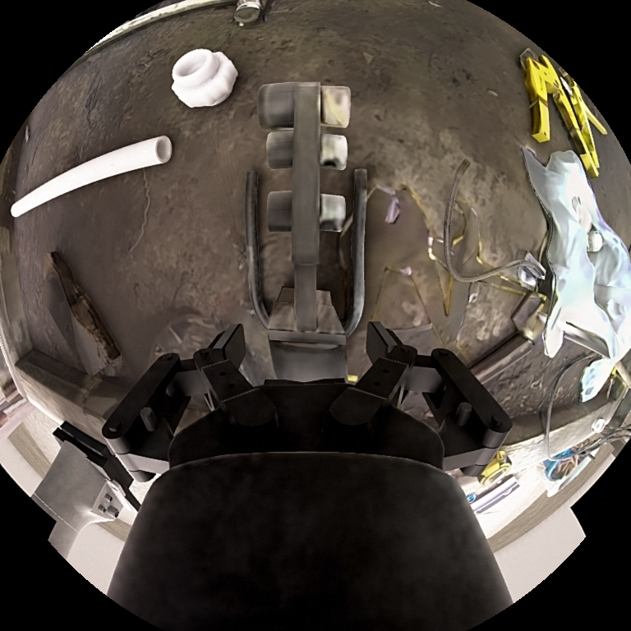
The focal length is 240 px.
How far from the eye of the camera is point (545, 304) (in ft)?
0.690

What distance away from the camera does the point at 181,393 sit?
0.100 m

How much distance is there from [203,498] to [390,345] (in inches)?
4.21

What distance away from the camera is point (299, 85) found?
0.305 ft

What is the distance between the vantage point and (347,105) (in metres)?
0.102

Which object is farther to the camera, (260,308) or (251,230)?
(260,308)

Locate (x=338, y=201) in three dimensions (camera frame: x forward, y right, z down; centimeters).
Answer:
(12.4, 1.3, -6.4)

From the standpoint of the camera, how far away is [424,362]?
0.105 meters

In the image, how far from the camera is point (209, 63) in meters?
0.112

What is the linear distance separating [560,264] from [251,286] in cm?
36.6

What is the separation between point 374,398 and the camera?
0.065 metres

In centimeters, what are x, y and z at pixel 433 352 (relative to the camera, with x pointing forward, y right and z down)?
(10.5, 5.6, 1.7)

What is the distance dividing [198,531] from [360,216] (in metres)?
0.232

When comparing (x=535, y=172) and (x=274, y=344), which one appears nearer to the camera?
(x=274, y=344)

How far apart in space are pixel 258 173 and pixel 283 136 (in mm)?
104

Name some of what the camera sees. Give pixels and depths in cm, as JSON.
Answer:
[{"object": "grey pipe welding heater", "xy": [299, 355], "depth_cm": 13.5}, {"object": "white plastic bag", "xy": [577, 318], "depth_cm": 16.2}, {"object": "white union fitting", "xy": [193, 87], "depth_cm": 13.3}, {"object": "long dark bar", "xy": [498, 363], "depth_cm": 25.1}, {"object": "white pipe", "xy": [94, 170], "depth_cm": 16.8}]

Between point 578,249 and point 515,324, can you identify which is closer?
point 578,249

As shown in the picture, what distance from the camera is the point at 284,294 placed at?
0.221 metres
